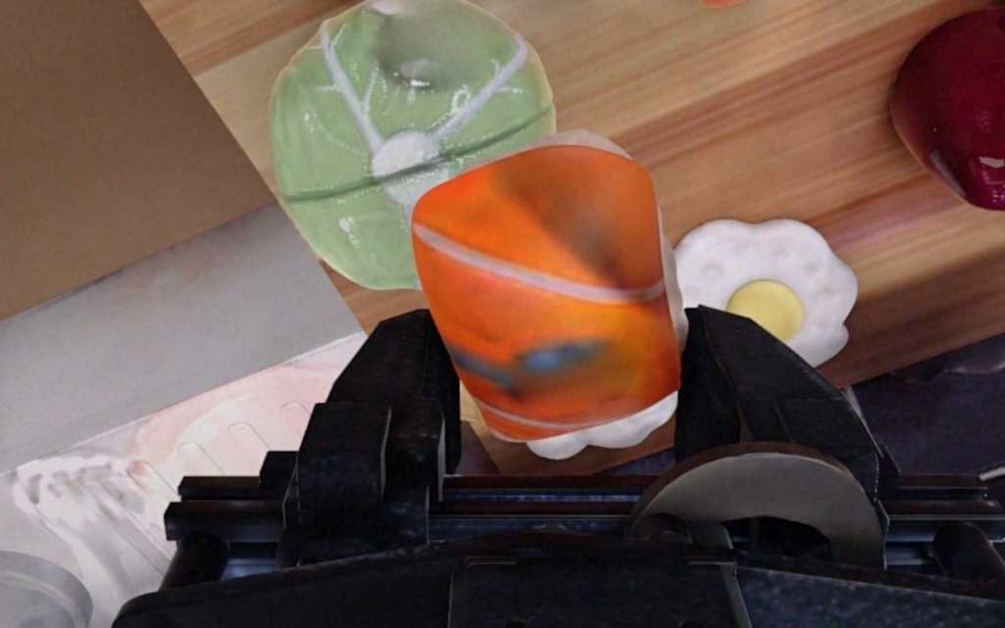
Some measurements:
the orange salmon sushi @ [607, 325] width (real) (cm)	3.5
the orange salmon sushi @ [607, 325] distance to camera (cm)	14.6
